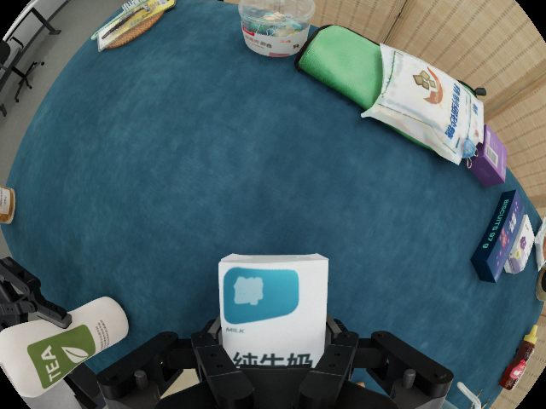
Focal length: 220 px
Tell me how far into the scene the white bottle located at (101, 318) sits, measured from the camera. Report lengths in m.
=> Roughly 0.176 meters.
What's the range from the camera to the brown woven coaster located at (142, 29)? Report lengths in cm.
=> Maybe 28.0 centimeters.
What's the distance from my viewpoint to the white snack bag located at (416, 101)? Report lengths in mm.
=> Depth: 203 millimeters.
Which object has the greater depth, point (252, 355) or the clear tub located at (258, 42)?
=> The clear tub located at (258, 42), it's more distant.
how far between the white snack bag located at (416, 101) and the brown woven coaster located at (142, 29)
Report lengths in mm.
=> Looks like 496 millimeters.
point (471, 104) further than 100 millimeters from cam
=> yes
